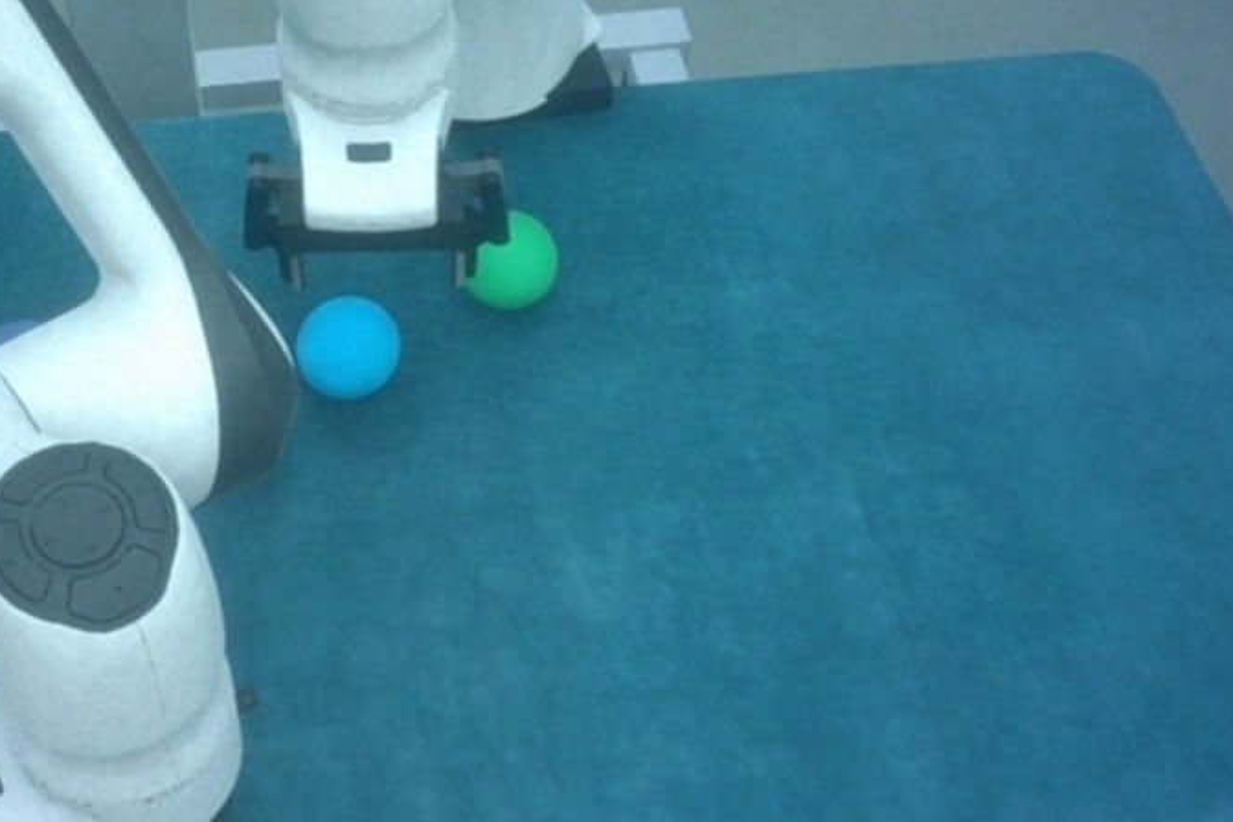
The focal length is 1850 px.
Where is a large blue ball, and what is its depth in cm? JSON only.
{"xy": [329, 357], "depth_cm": 109.4}
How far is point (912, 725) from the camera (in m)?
1.000
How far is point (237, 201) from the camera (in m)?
1.245
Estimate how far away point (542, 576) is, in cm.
105.7
